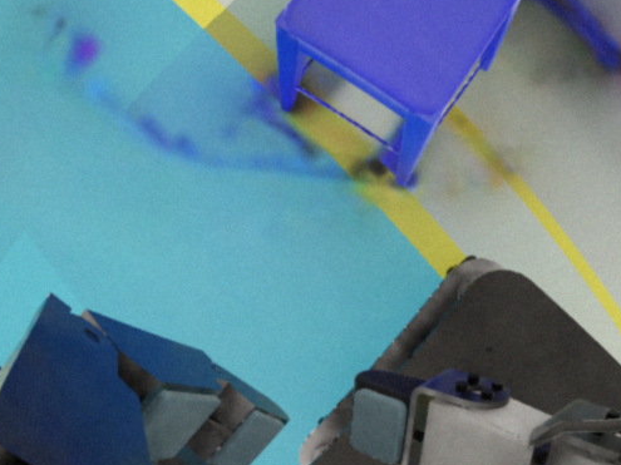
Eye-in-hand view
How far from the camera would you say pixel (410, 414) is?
About 13.5 cm.
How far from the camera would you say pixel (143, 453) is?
About 6.1 cm.
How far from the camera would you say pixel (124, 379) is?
About 9.1 cm.
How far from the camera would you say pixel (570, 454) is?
About 9.7 cm.
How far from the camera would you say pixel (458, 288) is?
About 96.2 cm.
